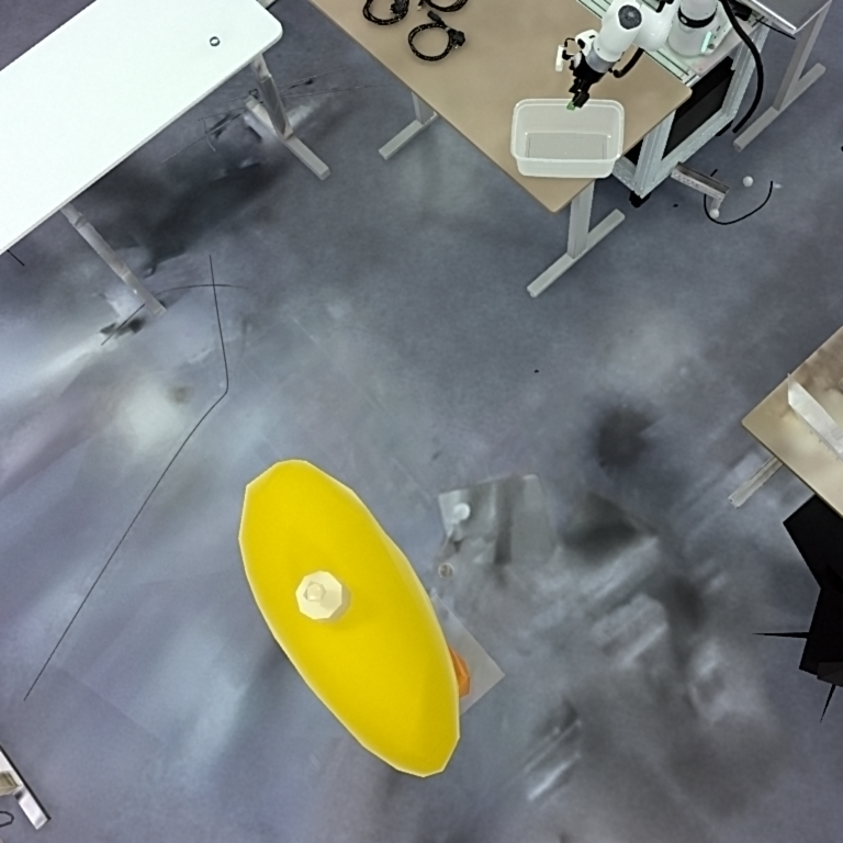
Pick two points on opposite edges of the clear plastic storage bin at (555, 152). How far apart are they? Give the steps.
True span ≈ 33.0 cm
Edges: (511, 138), (623, 138)
Span in pixels = 623 - 511 = 112 px
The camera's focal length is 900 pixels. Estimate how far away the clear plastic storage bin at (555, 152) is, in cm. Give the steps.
Depth = focal length × true span / span in pixels = 900 × 33.0 / 112 = 265.2 cm
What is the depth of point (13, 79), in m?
3.160
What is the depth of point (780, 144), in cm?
373.0
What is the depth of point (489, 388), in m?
3.534
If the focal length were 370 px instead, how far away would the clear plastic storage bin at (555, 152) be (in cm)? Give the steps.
Depth = focal length × true span / span in pixels = 370 × 33.0 / 112 = 109.0 cm
